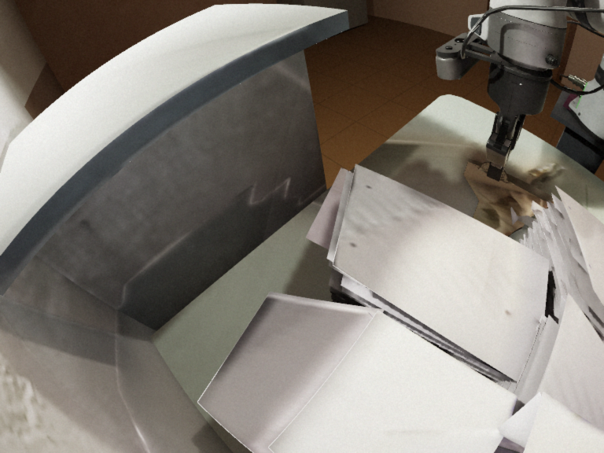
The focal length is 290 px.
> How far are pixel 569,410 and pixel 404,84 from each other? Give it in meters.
2.24 metres
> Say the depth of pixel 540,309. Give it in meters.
0.19 metres
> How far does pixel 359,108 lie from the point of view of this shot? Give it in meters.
1.79 metres
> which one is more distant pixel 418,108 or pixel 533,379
pixel 418,108
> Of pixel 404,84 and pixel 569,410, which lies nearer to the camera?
pixel 569,410
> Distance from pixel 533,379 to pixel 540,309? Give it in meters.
0.07 metres
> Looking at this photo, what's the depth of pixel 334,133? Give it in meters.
1.67 metres
